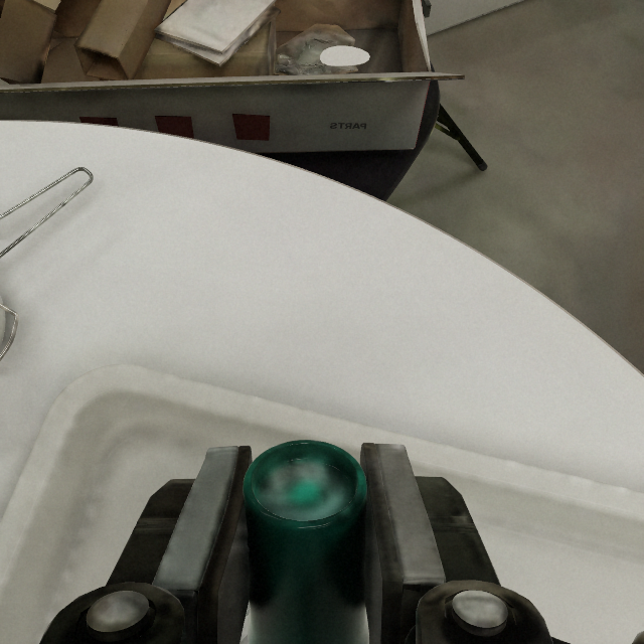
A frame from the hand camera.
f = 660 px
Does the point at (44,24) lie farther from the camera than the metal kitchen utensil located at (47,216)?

Yes.

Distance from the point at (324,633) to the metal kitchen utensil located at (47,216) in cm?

29.8

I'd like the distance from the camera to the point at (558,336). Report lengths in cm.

34.0

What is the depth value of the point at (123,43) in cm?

58.2

